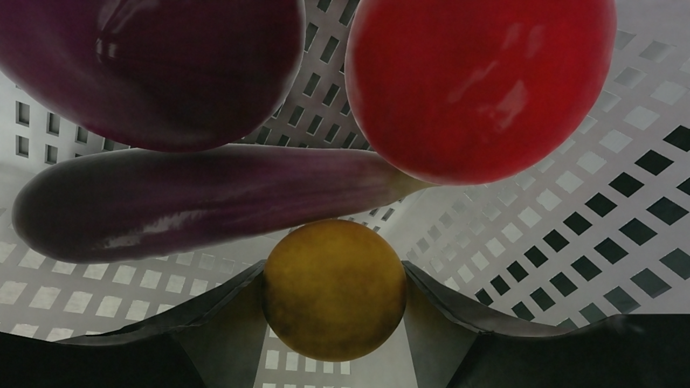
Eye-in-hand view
How far left or right of the fingertips is the white plastic basket at [663, 22]? right: 123 mm
How much farther forward along the gripper's pointing direction is the white plastic basket at [663, 22] than the fingertips? 39 mm
